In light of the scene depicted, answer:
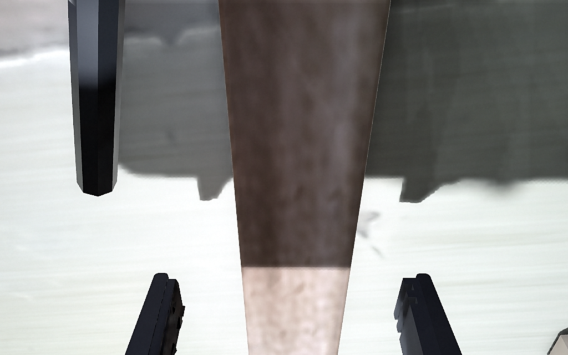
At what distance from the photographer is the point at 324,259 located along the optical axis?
12.0 cm

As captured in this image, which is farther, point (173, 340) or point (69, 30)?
point (173, 340)

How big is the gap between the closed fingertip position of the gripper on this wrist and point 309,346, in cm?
3.7

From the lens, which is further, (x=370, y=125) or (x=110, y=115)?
(x=370, y=125)

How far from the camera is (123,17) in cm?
6.2

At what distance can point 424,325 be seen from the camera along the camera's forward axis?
10.4cm

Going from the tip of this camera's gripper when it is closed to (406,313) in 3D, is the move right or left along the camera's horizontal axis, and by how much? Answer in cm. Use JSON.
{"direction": "right", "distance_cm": 2.9}

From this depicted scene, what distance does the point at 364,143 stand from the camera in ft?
0.32

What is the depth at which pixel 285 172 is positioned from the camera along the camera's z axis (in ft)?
0.33

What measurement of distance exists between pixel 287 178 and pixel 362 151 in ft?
0.06

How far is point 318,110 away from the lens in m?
0.09

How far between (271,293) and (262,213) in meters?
0.03

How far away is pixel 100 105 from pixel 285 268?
7.3cm

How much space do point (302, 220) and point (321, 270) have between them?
0.067ft

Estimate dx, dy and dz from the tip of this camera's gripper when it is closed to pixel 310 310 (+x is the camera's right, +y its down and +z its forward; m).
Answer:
(0.006, 0.009, 0.015)

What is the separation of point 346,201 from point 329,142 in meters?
0.02

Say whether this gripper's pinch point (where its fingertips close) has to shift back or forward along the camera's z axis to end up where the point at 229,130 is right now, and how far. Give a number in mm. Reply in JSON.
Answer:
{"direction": "back", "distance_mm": 25}

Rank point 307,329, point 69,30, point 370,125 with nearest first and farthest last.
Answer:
point 69,30, point 370,125, point 307,329

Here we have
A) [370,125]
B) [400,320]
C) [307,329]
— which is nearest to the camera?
[370,125]

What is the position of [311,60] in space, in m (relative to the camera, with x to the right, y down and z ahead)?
(0.005, -0.023, 0.085)

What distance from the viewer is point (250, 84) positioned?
8.8 cm

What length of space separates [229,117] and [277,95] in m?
0.01

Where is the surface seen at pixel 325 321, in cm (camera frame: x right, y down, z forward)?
(1.3, 4.6, 13.9)

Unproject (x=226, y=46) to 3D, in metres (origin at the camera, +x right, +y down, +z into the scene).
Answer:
(-0.011, -0.025, 0.083)

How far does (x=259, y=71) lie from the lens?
0.09 m

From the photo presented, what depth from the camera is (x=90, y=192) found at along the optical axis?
0.08m

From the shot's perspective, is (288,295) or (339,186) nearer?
(339,186)
